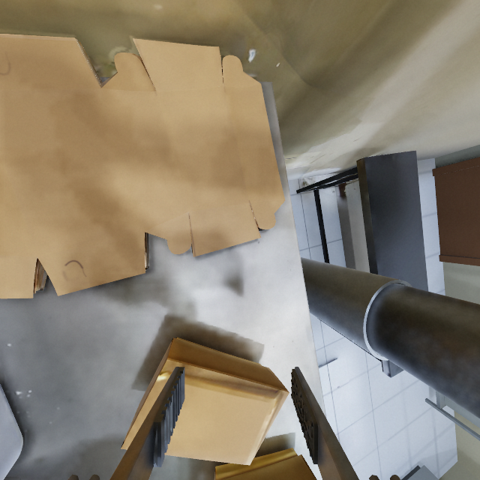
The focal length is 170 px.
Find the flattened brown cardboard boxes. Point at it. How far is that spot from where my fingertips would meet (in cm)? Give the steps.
Where the fingertips would meet: pixel (237, 382), depth ≈ 12.7 cm
Flattened brown cardboard boxes: pixel (116, 173), depth ≈ 17.1 cm
Forward = object depth − fingertip depth = 17.1 − 12.7 = 4.4 cm
Right of the fingertips ≈ -12.2 cm
Down from the fingertips ≈ -17.4 cm
Total distance = √(forward² + right² + down²) = √(4.4² + (-12.2)² + (-17.4)²) = 21.7 cm
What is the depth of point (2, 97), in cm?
14.5
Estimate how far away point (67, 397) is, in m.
0.184
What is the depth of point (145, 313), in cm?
20.2
